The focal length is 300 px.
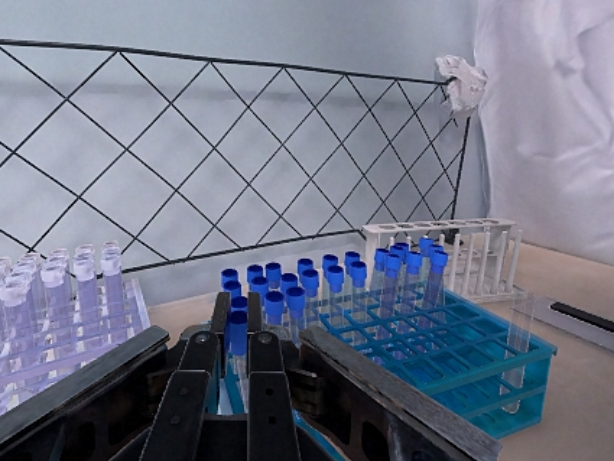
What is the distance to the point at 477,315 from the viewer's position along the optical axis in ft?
1.035

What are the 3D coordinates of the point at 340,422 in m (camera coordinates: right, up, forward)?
(0.008, -0.066, 0.119)

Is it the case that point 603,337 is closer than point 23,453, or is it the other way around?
point 23,453

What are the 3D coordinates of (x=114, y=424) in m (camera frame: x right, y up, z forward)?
(-0.066, -0.065, 0.100)

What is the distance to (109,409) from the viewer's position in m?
0.096

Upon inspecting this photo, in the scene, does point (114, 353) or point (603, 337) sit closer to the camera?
point (114, 353)

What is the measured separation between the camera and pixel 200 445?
0.080 m

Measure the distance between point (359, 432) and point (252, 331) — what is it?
4.8cm

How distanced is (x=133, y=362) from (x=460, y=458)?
0.304 feet

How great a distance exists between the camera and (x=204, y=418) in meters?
0.089

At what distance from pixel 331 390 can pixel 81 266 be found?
230 mm

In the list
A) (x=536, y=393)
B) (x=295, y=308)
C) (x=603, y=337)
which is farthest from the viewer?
(x=603, y=337)

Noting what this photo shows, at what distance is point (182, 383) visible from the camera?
0.089 metres

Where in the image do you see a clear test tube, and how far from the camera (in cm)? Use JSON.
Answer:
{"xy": [522, 344], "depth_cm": 27.2}

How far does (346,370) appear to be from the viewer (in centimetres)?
10.8

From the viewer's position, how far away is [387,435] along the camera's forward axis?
0.096 m

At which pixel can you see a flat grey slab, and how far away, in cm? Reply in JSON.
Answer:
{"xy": [593, 327], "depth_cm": 42.7}

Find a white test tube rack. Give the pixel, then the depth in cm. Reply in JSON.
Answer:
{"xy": [470, 282], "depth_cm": 50.9}

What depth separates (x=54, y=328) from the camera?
228 mm
